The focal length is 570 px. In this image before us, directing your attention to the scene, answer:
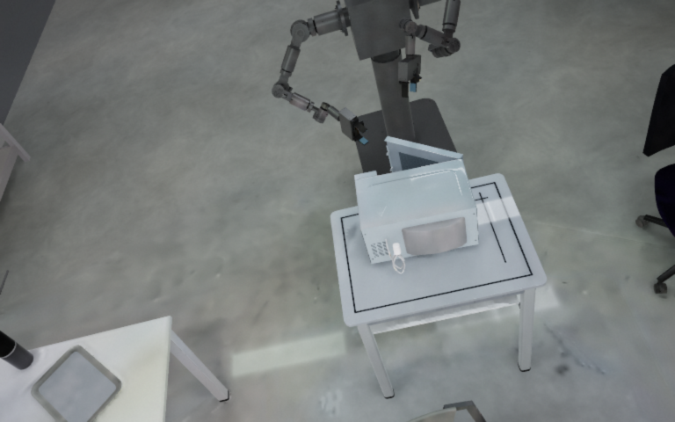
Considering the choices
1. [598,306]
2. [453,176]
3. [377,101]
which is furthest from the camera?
[377,101]

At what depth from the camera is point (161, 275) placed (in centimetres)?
365.8

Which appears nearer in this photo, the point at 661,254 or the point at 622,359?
the point at 622,359

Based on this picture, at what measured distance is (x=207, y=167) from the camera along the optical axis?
4.228 m

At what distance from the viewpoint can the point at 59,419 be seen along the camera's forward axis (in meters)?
2.269

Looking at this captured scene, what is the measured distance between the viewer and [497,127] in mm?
3823

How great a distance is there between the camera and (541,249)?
10.357ft

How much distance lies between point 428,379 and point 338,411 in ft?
1.555

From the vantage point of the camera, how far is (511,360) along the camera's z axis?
280.1 centimetres

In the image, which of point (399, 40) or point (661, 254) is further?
point (661, 254)

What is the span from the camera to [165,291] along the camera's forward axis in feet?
11.701

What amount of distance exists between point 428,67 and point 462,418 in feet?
8.881

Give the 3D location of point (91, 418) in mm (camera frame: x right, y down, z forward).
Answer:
(-965, 817, 2238)

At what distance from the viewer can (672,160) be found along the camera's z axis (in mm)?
3338

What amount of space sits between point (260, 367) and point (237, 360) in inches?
5.93

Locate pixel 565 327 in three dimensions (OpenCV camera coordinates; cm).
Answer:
(113.9, 58.2, 284.4)

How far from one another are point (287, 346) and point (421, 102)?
1669 mm
